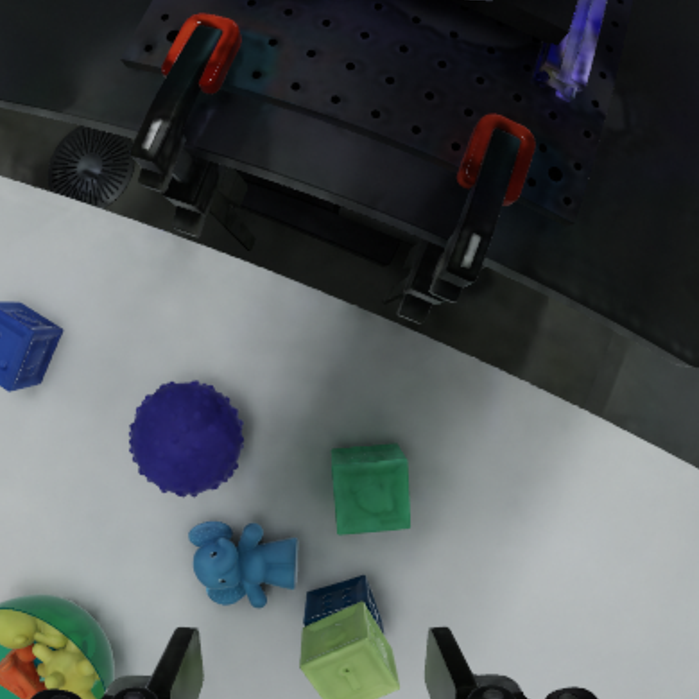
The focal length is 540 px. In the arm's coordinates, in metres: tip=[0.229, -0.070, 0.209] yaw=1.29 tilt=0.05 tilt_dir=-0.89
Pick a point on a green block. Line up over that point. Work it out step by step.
Green block: at (362, 504)
Spot straight below the gripper: (322, 454)
Error right in the image ≈ 0.029 m
Error up in the image ≈ -0.024 m
Image right, in the arm's axes = (cos(yaw), sin(yaw)) = (cos(1.29), sin(1.29)) = (0.277, 0.961)
Image up, in the arm's axes = (-sin(yaw), cos(yaw)) = (-0.961, 0.277)
Move = error right · image right + error up · image up = 0.029 · (0.277, 0.961) + (-0.024) · (-0.961, 0.277) = (0.031, 0.021) m
Goal = tip + move = (0.229, -0.070) + (0.031, 0.021) = (0.260, -0.049) m
Length of the move = √(0.031² + 0.021²) = 0.037 m
Already lined up (within 0.02 m)? 0.037 ≥ 0.02, so no
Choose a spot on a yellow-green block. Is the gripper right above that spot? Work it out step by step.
Yellow-green block: at (364, 662)
Spot straight below the gripper: (322, 454)
Error right in the image ≈ 0.031 m
Error up in the image ≈ -0.125 m
Image right, in the arm's axes = (cos(yaw), sin(yaw)) = (cos(1.29), sin(1.29)) = (0.277, 0.961)
Image up, in the arm's axes = (-sin(yaw), cos(yaw)) = (-0.961, 0.277)
Move = error right · image right + error up · image up = 0.031 · (0.277, 0.961) + (-0.125) · (-0.961, 0.277) = (0.129, -0.005) m
Goal = tip + move = (0.229, -0.070) + (0.129, -0.005) = (0.358, -0.075) m
Length of the move = √(0.129² + (-0.005)²) = 0.129 m
Lined up (within 0.02 m)? 0.129 ≥ 0.02, so no
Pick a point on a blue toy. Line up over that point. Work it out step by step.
Blue toy: at (258, 563)
Spot straight below the gripper: (322, 454)
Error right in the image ≈ -0.051 m
Error up in the image ≈ -0.084 m
Image right, in the arm's axes = (cos(yaw), sin(yaw)) = (cos(1.29), sin(1.29)) = (0.277, 0.961)
Image up, in the arm's axes = (-sin(yaw), cos(yaw)) = (-0.961, 0.277)
Move = error right · image right + error up · image up = -0.051 · (0.277, 0.961) + (-0.084) · (-0.961, 0.277) = (0.067, -0.072) m
Goal = tip + move = (0.229, -0.070) + (0.067, -0.072) = (0.296, -0.142) m
Length of the move = √(0.067² + (-0.072)²) = 0.098 m
Already lined up (within 0.02 m)? 0.098 ≥ 0.02, so no
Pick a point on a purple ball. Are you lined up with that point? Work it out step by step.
Purple ball: at (172, 427)
Spot straight below the gripper: (322, 454)
Error right in the image ≈ -0.098 m
Error up in the image ≈ 0.037 m
Image right, in the arm's axes = (cos(yaw), sin(yaw)) = (cos(1.29), sin(1.29)) = (0.277, 0.961)
Image up, in the arm's axes = (-sin(yaw), cos(yaw)) = (-0.961, 0.277)
Move = error right · image right + error up · image up = -0.098 · (0.277, 0.961) + 0.037 · (-0.961, 0.277) = (-0.063, -0.084) m
Goal = tip + move = (0.229, -0.070) + (-0.063, -0.084) = (0.166, -0.154) m
Length of the move = √((-0.063)² + (-0.084)²) = 0.105 m
Lined up (within 0.02 m)? 0.105 ≥ 0.02, so no
